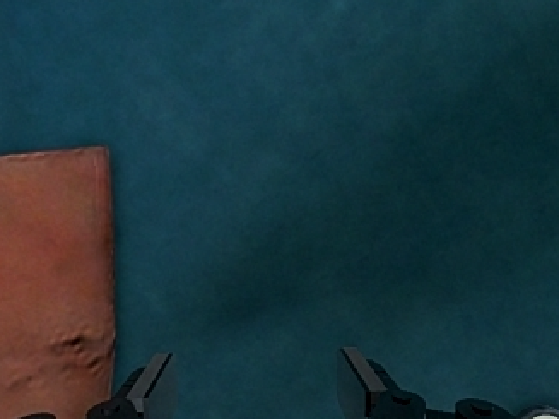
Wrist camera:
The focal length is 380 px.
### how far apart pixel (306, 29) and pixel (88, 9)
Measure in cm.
approximately 10.0 cm

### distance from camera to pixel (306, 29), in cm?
approximately 18.7 cm

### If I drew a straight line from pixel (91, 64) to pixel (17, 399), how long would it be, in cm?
approximately 15.9 cm

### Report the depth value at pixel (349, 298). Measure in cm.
approximately 19.0 cm

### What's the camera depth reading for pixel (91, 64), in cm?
approximately 18.0 cm

